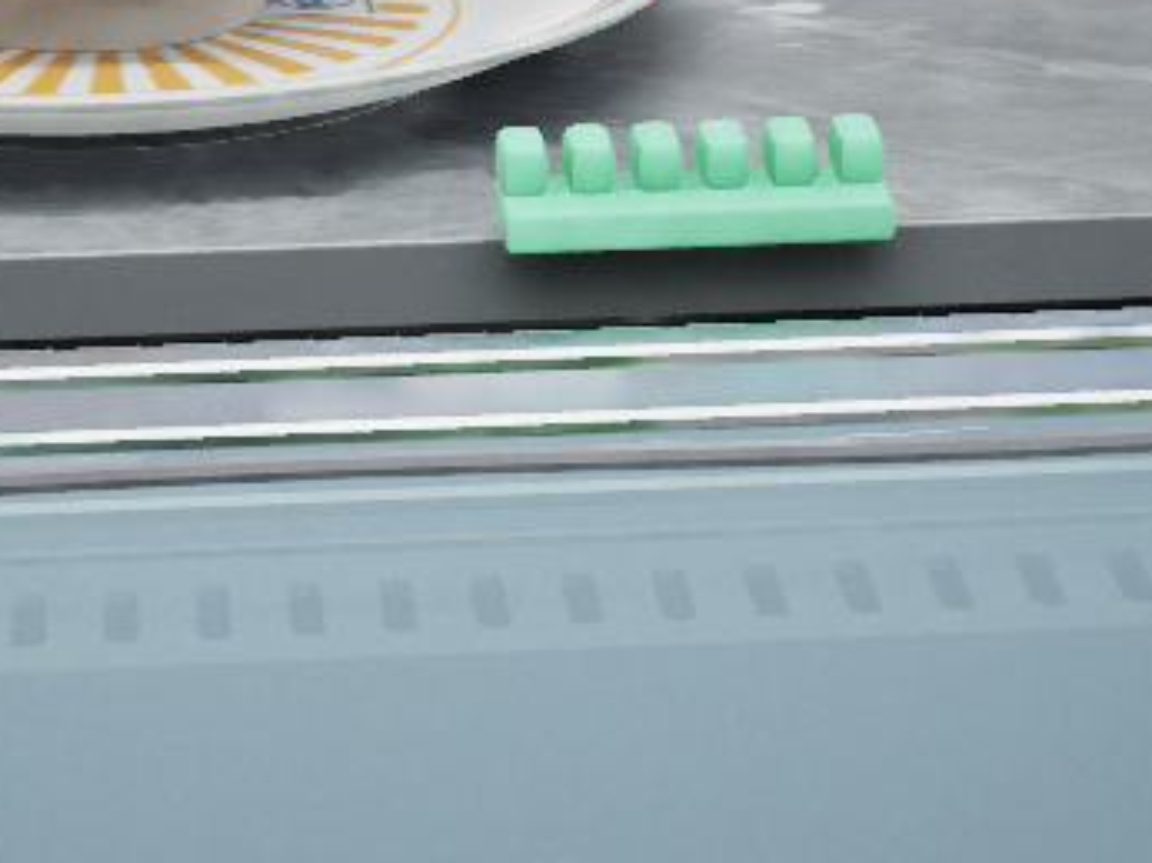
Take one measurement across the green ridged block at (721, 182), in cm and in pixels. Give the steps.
True size ~ 5.4 cm
Endpoints: (496, 191), (881, 176)
Size in the image = sqrt((881 - 496)**2 + (191 - 176)**2) = 385 px
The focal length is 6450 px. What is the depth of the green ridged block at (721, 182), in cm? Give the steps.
Distance from the camera = focal length * true size / size in the image = 6450 * 5.4 / 385 = 90.5 cm
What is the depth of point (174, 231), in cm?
90.6
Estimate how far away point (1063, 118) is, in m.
0.953
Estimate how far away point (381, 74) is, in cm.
91.7
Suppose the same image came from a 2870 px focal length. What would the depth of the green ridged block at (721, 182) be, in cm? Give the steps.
Distance from the camera = focal length * true size / size in the image = 2870 * 5.4 / 385 = 40.3 cm
